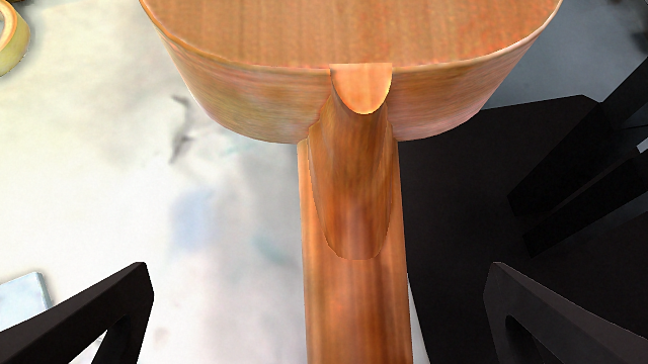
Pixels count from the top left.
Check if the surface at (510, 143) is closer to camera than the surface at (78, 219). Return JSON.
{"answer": false}
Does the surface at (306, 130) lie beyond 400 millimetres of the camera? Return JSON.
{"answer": false}
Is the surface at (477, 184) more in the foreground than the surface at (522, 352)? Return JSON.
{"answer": false}
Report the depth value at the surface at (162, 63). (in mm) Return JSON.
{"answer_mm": 399}
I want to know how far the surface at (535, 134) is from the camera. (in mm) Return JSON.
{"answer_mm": 991}
